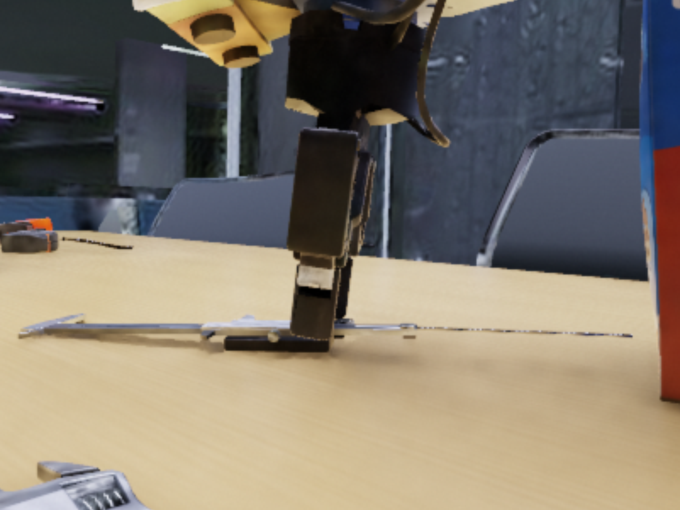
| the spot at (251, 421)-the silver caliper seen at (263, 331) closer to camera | the spot at (251, 421) |
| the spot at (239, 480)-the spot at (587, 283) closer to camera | the spot at (239, 480) |
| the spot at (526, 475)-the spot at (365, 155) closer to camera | the spot at (526, 475) |
